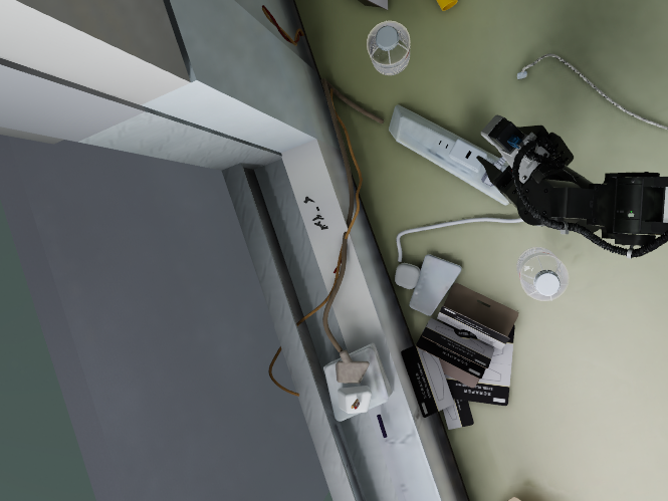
the point at <171, 39> camera depth: 0.629 m
the packaging card near <429, 388> camera range: 1.172 m
est. distance the point at <477, 176> to the packaging card near <429, 388>: 0.353 m
distance the point at <580, 351> to the point at <662, 44>: 0.490 m
measured depth of the point at <580, 351>: 1.159 m
closer to viewer the point at <477, 176> vs the point at <152, 42>: The point at <152, 42>
camera depth of the point at <522, 394>: 1.180 m
